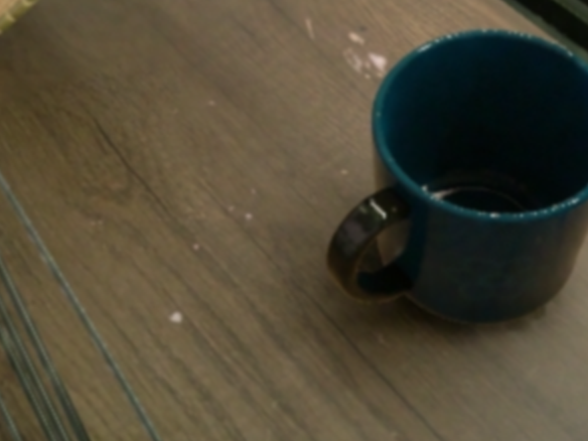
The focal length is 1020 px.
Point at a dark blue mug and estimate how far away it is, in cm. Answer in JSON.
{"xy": [475, 181], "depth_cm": 45.5}
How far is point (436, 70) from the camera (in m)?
0.409
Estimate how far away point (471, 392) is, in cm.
40.0
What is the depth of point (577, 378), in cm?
40.2
